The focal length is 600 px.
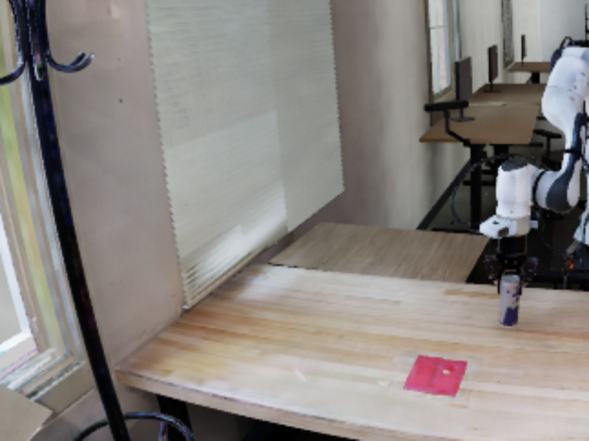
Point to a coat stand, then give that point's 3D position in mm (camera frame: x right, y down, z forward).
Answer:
(35, 19), at (-440, -331, 902)

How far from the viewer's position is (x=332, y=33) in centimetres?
264.2

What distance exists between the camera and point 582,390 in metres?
1.215

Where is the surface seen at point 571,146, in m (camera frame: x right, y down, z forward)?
(0.680, -0.176, 1.351)

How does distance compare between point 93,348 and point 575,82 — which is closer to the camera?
point 93,348

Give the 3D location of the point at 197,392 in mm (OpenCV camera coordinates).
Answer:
(-237, 420, 1408)

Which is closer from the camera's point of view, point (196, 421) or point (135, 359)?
point (135, 359)

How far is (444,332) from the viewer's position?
155.7cm

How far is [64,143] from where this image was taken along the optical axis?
133.1 cm

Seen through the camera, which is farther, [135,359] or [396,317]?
[396,317]

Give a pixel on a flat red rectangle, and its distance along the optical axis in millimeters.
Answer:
(416, 383), 1351 millimeters

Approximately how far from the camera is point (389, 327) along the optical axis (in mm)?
1621

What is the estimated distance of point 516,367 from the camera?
4.436 feet

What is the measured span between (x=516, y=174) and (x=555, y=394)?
528 millimetres

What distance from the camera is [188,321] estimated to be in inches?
69.28

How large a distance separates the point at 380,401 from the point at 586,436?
46.3 cm

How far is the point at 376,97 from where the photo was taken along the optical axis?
3222mm

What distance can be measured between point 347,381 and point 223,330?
44.8 centimetres

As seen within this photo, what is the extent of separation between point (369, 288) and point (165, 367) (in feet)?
2.265
